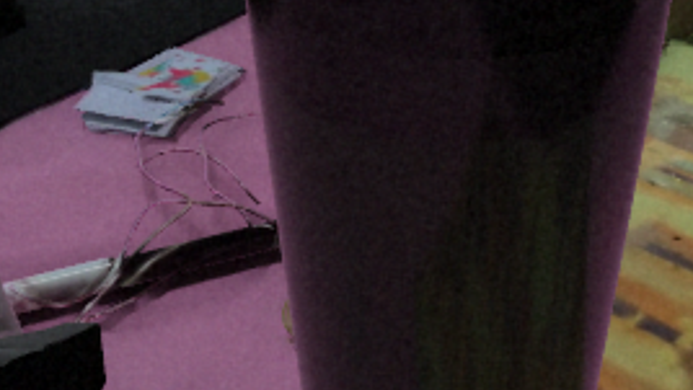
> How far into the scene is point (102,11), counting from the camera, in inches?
16 in.
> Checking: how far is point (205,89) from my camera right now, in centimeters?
34 cm.
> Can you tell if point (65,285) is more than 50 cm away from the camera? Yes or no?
No.
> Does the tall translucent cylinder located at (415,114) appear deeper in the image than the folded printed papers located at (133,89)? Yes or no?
No.
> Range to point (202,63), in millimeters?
360 mm.
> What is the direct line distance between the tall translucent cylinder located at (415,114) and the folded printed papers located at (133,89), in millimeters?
291 mm.
